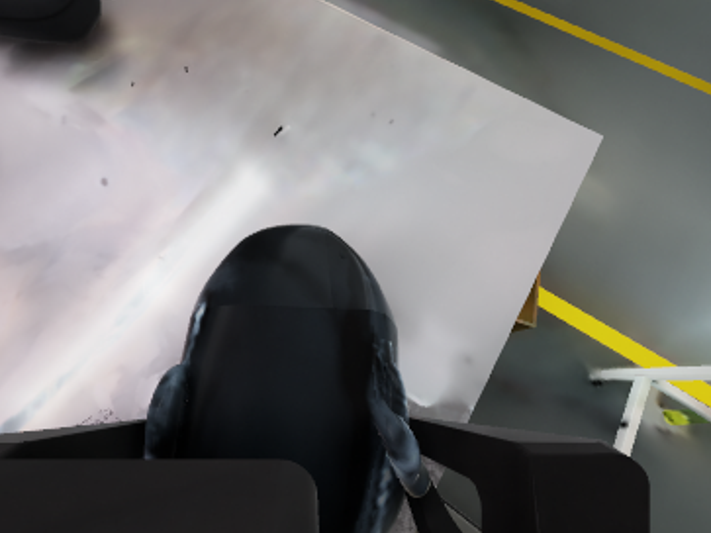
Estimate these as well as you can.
Guess how far the spot at pixel x=588, y=257 is from the lens. 1233 millimeters
Say which is nearer to the lens: the spot at pixel x=284, y=353 or the spot at pixel x=672, y=267. The spot at pixel x=284, y=353
What's the depth to the spot at pixel x=261, y=416? 90 millimeters
How far from the camera would you say the spot at pixel x=326, y=345 is? 103 millimeters
How far from the camera would you say the spot at pixel x=138, y=436 is? 77 millimeters
